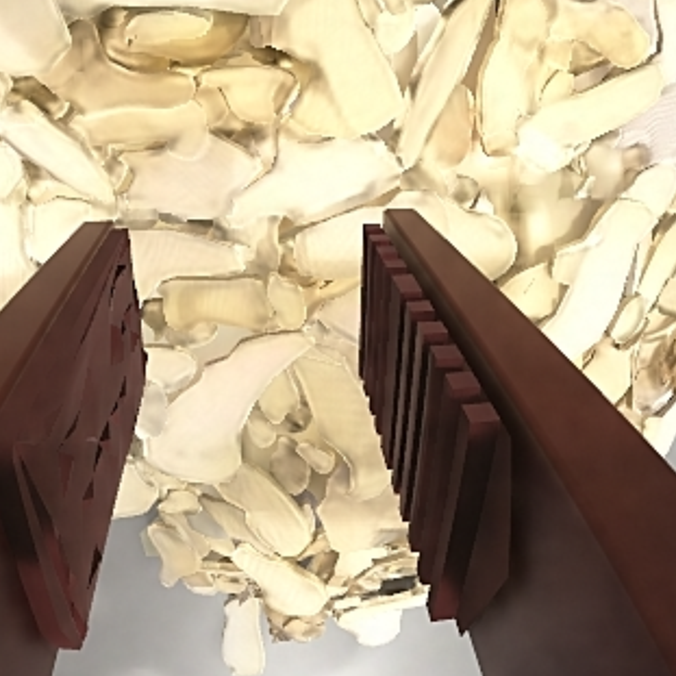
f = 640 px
- the spot at pixel x=320, y=653 range from camera: 0.26 meters.
- the spot at pixel x=335, y=442 range from camera: 0.17 meters.
- the spot at pixel x=201, y=229 range from camera: 0.16 meters.
- the spot at pixel x=279, y=135 range from camera: 0.15 meters.
- the spot at pixel x=609, y=366 range from camera: 0.20 meters.
- the spot at pixel x=559, y=240 range from camera: 0.17 meters.
